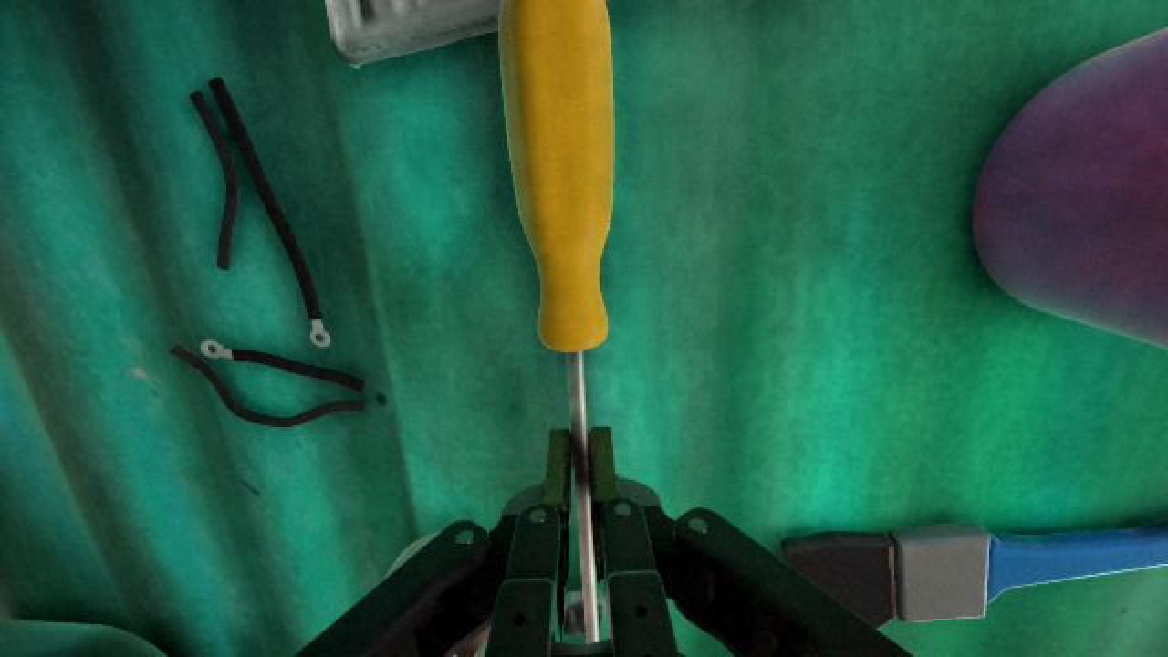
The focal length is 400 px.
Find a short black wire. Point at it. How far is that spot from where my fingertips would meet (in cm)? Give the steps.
Where the fingertips would meet: at (581, 455), depth ≈ 15.4 cm
Short black wire: at (272, 362), depth ≈ 19.2 cm
Ahead = object depth - fingertip depth = 19.2 - 15.4 = 3.8 cm
Right of the fingertips ≈ -14.8 cm
Down from the fingertips ≈ -3.2 cm
Straight-line distance = √(ahead² + right² + down²) = √(3.8² + (-14.8)² + (-3.2)²) = 15.6 cm
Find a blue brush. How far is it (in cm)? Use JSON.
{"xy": [960, 570], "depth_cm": 17.7}
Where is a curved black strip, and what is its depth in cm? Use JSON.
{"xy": [225, 396], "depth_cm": 20.1}
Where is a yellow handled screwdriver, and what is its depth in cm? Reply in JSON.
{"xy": [573, 139], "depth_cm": 10.3}
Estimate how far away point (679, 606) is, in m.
0.107
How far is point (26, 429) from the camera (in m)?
0.237
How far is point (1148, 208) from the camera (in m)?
0.093
